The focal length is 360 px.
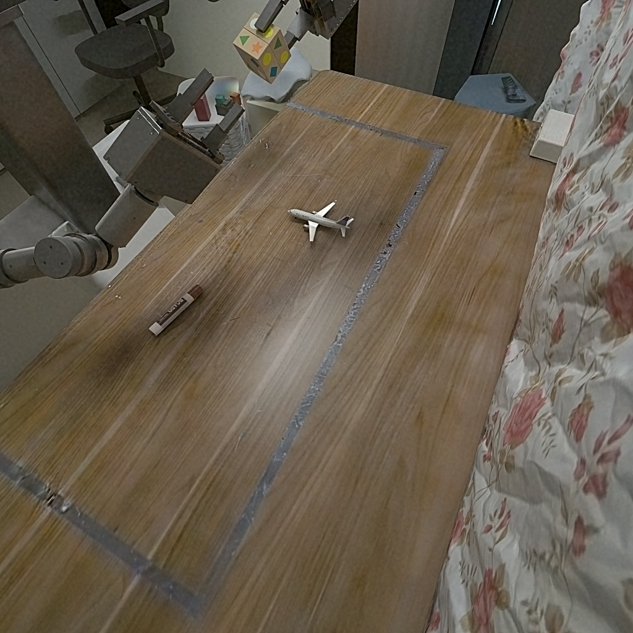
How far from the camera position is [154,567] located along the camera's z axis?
1.611 ft

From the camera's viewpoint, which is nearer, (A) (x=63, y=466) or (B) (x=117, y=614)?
(B) (x=117, y=614)

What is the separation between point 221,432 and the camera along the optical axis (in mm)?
579

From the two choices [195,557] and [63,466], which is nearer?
[195,557]

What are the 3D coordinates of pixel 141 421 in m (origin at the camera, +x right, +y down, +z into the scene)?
(-0.285, 0.171, 0.592)

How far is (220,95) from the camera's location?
144.4 centimetres

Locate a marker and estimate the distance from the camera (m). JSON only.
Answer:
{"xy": [188, 298], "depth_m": 0.690}

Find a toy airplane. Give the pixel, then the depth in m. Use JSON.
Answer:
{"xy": [316, 219], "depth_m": 0.778}

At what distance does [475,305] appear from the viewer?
2.245 feet

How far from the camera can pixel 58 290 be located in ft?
5.92

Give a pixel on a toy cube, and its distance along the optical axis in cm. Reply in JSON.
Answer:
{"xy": [272, 55], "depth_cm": 50.1}

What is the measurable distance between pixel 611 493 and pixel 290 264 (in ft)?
2.00

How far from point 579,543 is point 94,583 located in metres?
0.57

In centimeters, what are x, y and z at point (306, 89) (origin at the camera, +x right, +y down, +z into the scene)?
(-3.0, -67.1, 107.4)

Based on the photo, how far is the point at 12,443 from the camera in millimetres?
580

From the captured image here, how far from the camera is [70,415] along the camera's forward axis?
60.0cm

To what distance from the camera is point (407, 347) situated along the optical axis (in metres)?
0.64

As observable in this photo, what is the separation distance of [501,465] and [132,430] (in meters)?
0.54

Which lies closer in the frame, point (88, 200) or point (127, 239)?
point (127, 239)

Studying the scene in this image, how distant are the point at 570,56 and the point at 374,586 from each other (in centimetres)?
122.8
